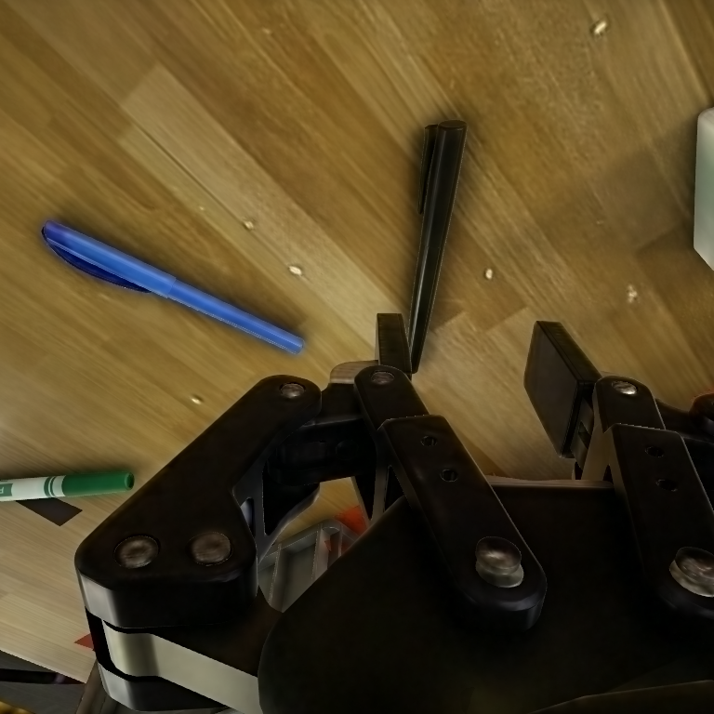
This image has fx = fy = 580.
the blue pen seen at column 181, row 292 from gripper fingertips: 17.2 centimeters.
the point at column 292, row 286 offset from gripper (L/R): 6.7 centimeters to the left.
three-part TCP move to the point at column 84, row 351: 18.9 centimeters to the left / 7.5 centimeters down / 13.9 centimeters forward.
jaw alignment to the point at column 111, row 118: 13.8 centimeters to the left / 5.1 centimeters up.
